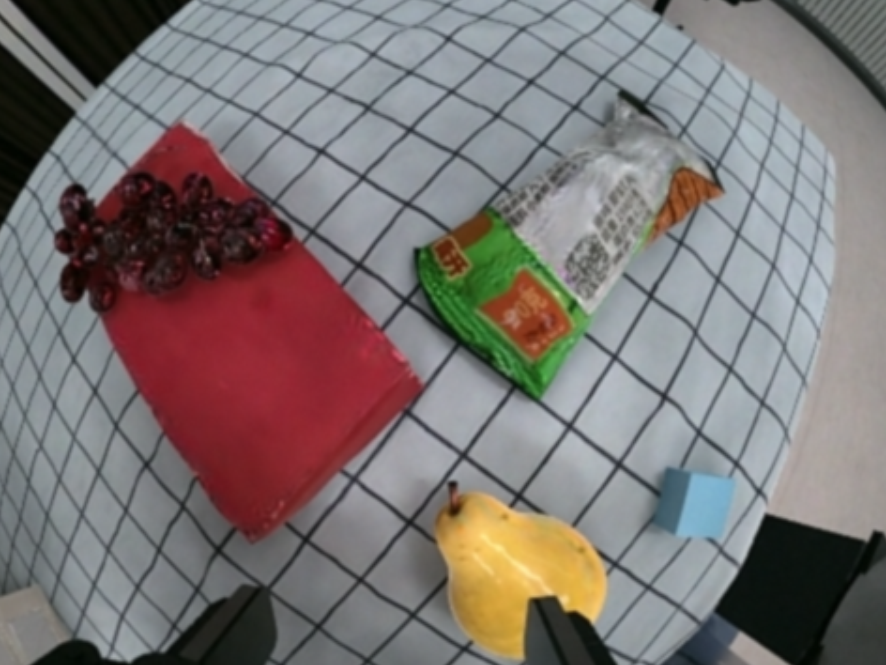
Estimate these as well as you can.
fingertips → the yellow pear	6.6 cm
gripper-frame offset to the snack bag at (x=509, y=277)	Right by 4.6 cm, then up by 11.1 cm, then forward by 9.2 cm
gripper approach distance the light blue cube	7.8 cm
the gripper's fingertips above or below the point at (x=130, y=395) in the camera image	Below
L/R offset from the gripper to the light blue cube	Right by 14.6 cm
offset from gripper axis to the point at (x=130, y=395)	Left by 19.7 cm, then up by 4.6 cm
